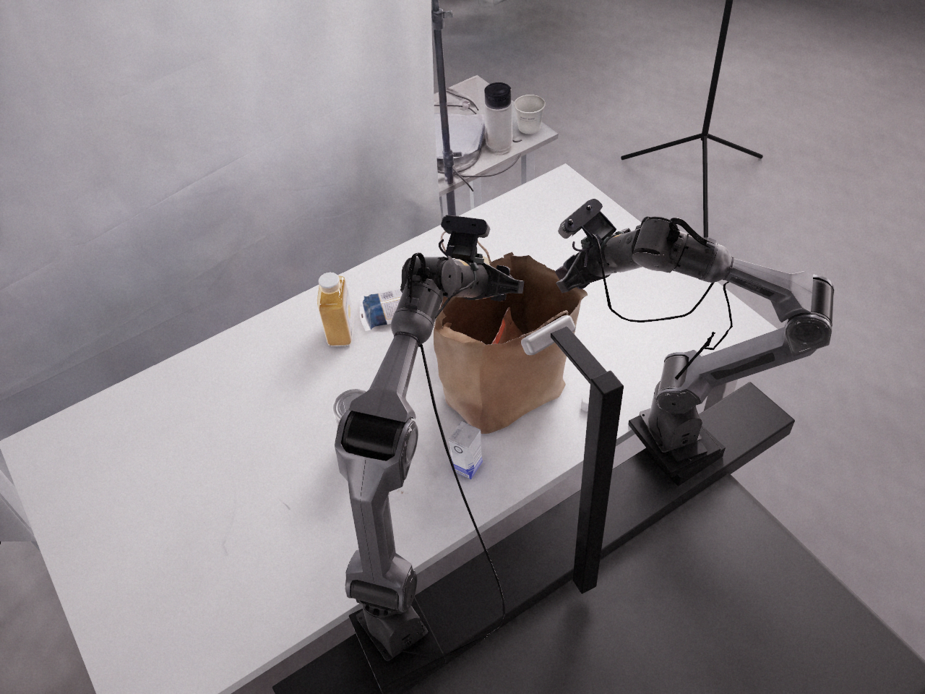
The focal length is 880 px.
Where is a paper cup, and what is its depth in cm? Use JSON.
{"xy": [530, 114], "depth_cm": 242.3}
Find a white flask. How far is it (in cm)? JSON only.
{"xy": [497, 110], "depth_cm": 234.4}
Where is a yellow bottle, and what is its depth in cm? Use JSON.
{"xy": [336, 314], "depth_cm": 173.6}
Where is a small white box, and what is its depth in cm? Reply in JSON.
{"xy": [467, 465], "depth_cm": 155.2}
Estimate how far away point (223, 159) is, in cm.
198.5
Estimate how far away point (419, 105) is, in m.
2.120
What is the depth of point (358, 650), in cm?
142.1
